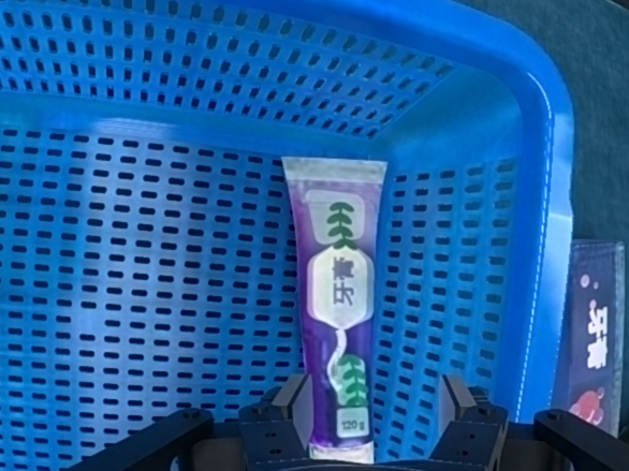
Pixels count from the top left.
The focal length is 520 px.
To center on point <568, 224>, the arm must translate right.
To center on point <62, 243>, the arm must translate left.
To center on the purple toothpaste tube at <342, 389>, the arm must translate left.
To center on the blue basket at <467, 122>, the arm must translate right.
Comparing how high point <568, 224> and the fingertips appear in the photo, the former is higher.
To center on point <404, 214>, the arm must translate right.
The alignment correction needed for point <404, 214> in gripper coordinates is 12 mm right and 68 mm up.
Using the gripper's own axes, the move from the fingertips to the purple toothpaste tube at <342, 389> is 16 mm left, 12 mm down and 56 mm forward.
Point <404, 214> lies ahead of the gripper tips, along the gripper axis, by 78 mm.
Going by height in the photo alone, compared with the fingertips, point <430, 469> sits lower.
